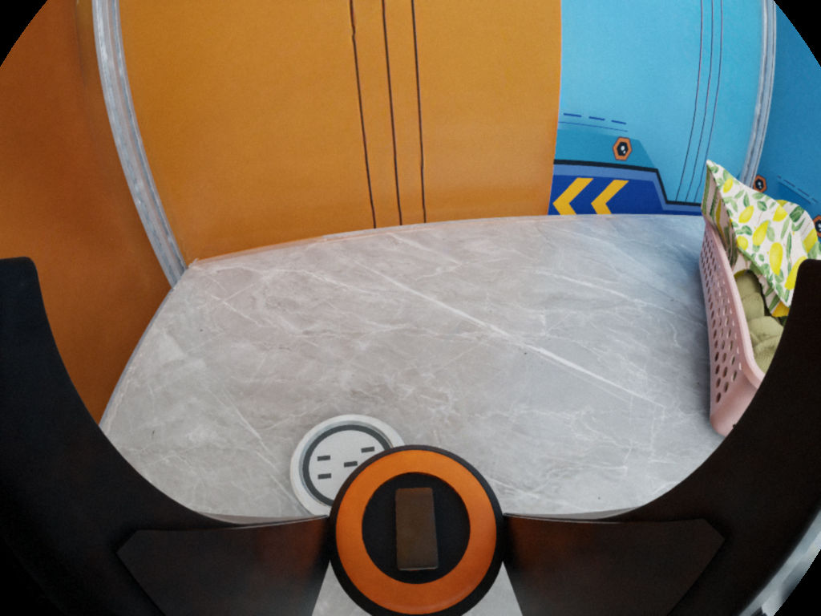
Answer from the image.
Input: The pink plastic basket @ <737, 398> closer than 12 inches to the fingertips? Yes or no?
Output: Yes
